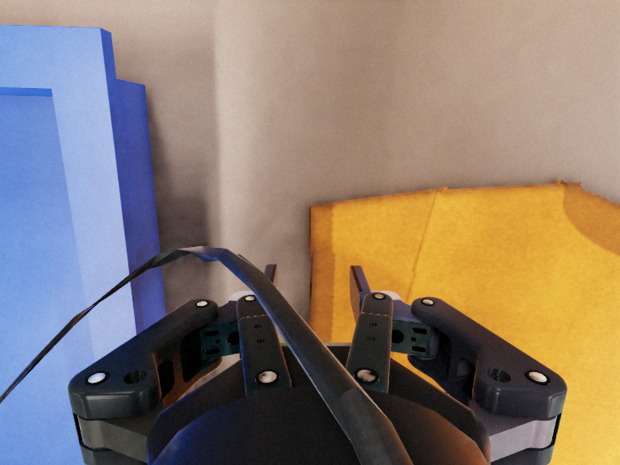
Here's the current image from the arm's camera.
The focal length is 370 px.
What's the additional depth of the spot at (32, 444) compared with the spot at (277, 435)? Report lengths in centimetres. 22.0 cm.
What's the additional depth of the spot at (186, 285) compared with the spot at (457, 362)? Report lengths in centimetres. 11.4 cm.
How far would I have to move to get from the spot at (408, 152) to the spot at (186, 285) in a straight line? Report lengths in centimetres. 16.2 cm.
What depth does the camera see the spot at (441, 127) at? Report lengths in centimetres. 21.1 cm.
